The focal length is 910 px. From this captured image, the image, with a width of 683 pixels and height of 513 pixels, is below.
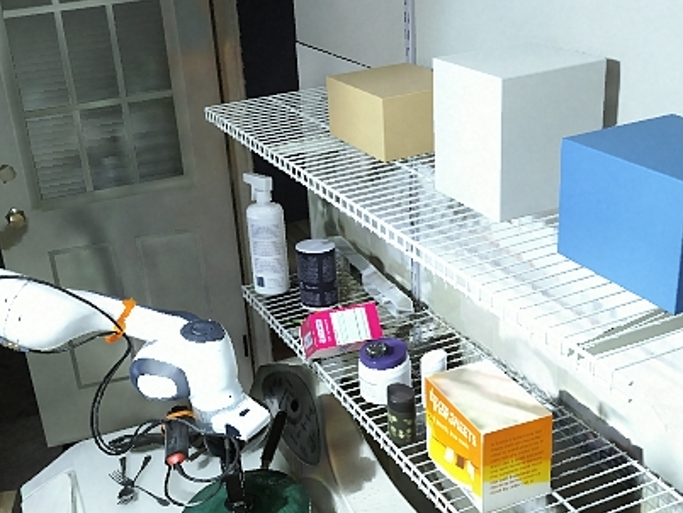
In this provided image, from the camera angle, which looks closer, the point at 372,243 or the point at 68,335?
the point at 68,335

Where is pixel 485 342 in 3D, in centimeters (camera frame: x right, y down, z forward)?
(27.6, 16.6, 174.7)

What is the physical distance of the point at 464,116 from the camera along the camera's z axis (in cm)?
126.7

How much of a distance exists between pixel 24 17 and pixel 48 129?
34.9cm

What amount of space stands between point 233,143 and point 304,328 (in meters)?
1.547

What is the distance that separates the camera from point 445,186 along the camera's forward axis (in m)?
1.358

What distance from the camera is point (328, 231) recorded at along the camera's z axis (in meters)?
2.344

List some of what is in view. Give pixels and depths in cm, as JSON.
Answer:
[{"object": "carton", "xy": [369, 111], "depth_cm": 153.6}, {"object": "orange box", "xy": [498, 450], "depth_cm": 125.1}]

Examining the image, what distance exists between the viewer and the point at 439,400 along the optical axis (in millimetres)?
1347

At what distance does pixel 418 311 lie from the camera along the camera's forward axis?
1.966m

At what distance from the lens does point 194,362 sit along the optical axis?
1.425m

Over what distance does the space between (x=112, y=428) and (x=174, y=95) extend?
4.158 ft

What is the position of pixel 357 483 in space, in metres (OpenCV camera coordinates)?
(0.031, 0.438, 1.740)

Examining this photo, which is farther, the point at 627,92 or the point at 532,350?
the point at 532,350

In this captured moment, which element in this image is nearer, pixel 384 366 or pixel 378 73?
pixel 384 366

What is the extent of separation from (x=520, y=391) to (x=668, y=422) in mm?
217

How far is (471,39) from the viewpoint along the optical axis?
1.566m

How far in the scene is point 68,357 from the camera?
318.1cm
